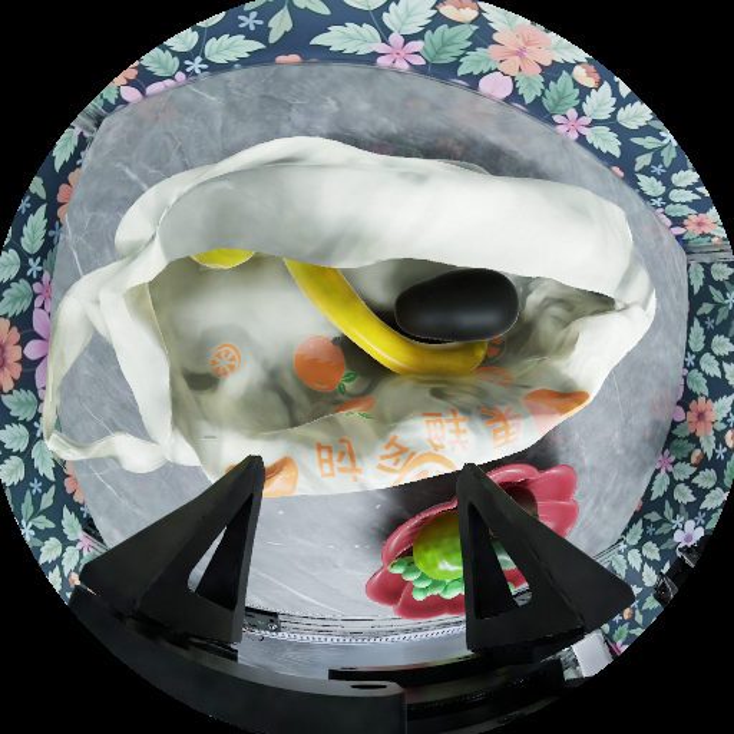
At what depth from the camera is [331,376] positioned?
0.200 meters

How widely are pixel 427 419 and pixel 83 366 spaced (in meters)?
0.366

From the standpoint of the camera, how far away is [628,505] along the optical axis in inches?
12.08

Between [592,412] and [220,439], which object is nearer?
[220,439]

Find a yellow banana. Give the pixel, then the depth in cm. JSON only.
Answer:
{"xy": [346, 306], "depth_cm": 16.8}

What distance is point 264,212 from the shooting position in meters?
0.073

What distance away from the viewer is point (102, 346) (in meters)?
0.180

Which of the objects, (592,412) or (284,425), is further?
(592,412)

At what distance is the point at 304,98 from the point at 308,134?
5.6 cm

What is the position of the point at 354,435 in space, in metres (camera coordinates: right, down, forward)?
(-0.007, 0.039, 0.146)

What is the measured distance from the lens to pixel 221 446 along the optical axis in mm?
154

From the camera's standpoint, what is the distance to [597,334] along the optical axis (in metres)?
0.124

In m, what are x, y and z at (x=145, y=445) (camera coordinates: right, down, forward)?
(-0.128, 0.045, 0.111)

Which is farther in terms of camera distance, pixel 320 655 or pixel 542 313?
pixel 320 655

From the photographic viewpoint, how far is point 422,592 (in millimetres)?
197

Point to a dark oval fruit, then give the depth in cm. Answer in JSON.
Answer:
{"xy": [449, 310], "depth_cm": 15.6}

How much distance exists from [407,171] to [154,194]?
13.1 cm

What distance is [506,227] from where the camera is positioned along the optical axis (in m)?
0.087

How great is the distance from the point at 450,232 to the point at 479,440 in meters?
0.104
